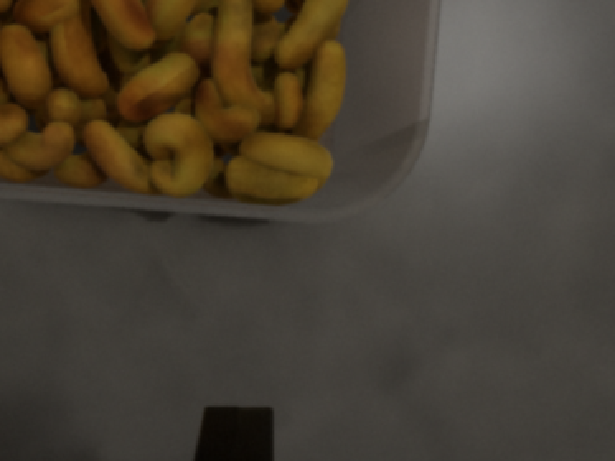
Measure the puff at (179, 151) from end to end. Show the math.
Physical size ~ 3.0 cm
Endpoints: (174, 114), (186, 197)
Size in pixels = sqrt((186 - 174)**2 + (197 - 114)**2) = 84 px
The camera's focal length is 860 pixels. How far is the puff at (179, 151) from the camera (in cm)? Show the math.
Distance from the camera = focal length * physical size / size in pixels = 860 * 3.0 / 84 = 30.7 cm
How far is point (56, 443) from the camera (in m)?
0.340
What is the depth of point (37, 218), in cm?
33.4
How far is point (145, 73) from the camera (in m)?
0.289
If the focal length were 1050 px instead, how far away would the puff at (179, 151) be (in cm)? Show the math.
Distance from the camera = focal length * physical size / size in pixels = 1050 * 3.0 / 84 = 37.5 cm
